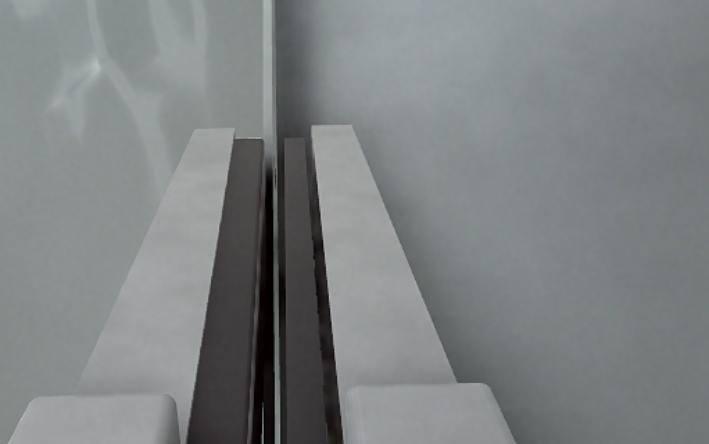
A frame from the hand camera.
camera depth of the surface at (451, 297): 8.7 cm
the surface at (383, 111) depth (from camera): 9.9 cm
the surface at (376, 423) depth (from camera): 3.4 cm
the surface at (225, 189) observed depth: 6.5 cm
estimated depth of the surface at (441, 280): 8.8 cm
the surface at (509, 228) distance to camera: 9.1 cm
